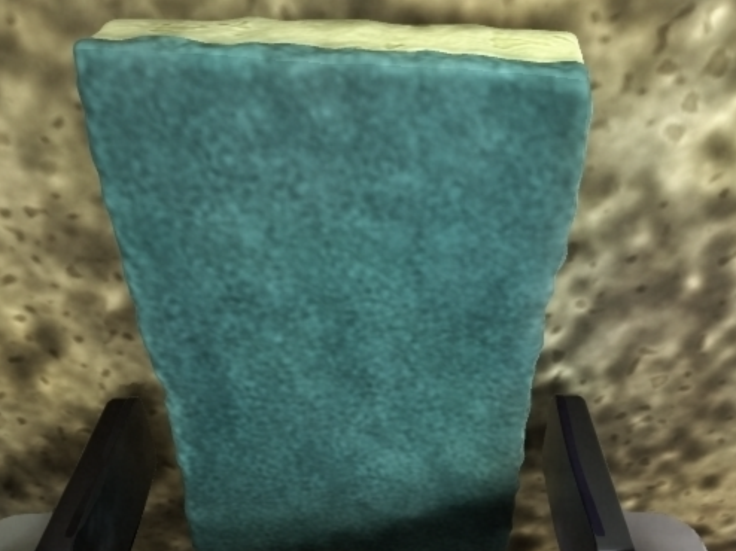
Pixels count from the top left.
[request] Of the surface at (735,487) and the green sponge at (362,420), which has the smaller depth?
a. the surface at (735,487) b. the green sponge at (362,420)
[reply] b
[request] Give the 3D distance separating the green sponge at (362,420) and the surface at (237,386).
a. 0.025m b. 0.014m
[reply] a
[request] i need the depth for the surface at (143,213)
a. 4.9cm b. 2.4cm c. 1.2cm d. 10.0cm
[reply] d
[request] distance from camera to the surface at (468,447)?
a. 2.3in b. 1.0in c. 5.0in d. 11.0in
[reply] c
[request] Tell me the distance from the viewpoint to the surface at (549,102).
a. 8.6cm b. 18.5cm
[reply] a
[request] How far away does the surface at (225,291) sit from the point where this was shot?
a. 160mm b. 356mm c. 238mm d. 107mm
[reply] d
